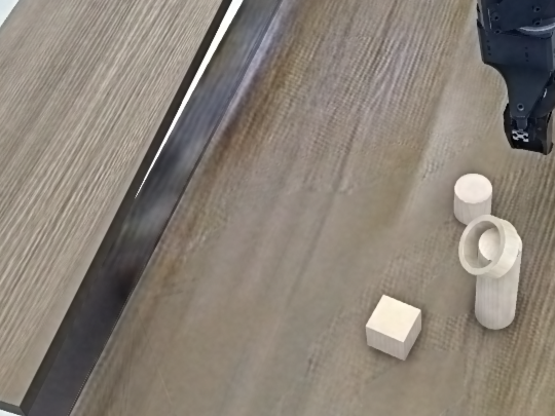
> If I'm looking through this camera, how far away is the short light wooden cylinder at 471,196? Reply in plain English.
The camera sees the short light wooden cylinder at 471,196 at a depth of 828 mm.
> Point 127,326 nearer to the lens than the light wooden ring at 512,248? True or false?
False.
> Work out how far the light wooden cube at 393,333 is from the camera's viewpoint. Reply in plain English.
The distance from the camera to the light wooden cube at 393,333 comes out to 771 mm.
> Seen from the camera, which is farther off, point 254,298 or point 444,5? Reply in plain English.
Given point 254,298 and point 444,5, the farther one from the lens is point 444,5.
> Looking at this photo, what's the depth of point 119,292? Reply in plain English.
Measured from the camera, point 119,292 is 850 mm away.
